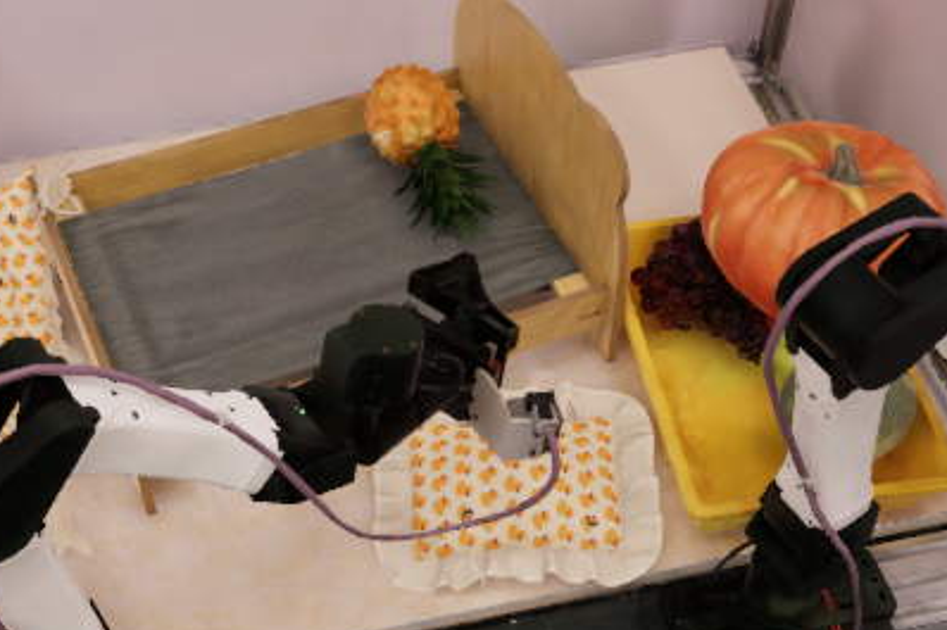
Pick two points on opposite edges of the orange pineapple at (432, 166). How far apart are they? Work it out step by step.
Physical size ≈ 19.1 cm
Opposite edges: (382, 74), (468, 232)
Size in the image = √((468 − 382)² + (232 − 74)²) = 180 px
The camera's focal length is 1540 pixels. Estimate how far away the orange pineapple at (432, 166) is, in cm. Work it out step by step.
Distance from the camera = focal length × physical size / size in the image = 1540 × 19.1 / 180 = 163.4 cm
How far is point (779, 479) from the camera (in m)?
1.24
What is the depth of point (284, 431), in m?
1.10
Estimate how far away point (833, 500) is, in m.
1.20
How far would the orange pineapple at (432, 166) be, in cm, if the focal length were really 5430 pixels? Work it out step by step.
Distance from the camera = focal length × physical size / size in the image = 5430 × 19.1 / 180 = 576.2 cm
